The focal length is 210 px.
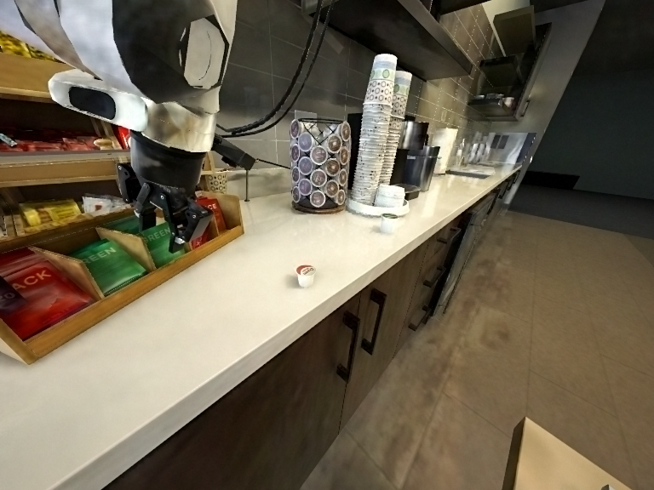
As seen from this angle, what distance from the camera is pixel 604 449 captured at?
2.802ft

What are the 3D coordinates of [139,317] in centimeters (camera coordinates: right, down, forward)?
(-25.1, 9.7, 27.5)

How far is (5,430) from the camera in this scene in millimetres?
169

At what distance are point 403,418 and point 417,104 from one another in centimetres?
191.4

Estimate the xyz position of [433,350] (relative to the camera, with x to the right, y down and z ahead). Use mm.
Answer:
(632, 627, 1227)

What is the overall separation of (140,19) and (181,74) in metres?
0.031

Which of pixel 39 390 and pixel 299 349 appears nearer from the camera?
pixel 39 390

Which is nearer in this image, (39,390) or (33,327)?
(39,390)

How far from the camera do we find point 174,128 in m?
0.218

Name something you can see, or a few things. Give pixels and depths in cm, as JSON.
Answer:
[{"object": "wooden tea box", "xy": [69, 203], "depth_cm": 29.4}, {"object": "drawer", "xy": [422, 283], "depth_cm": 93.8}]

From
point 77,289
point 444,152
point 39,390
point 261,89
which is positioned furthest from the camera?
point 444,152

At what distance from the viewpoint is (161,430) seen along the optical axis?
0.190 m

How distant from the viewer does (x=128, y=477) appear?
0.670 feet

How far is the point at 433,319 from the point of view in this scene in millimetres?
1441

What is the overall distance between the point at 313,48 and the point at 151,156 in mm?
874

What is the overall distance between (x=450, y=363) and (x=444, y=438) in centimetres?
38.6

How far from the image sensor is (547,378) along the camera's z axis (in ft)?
3.642

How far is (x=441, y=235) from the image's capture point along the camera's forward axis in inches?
33.98
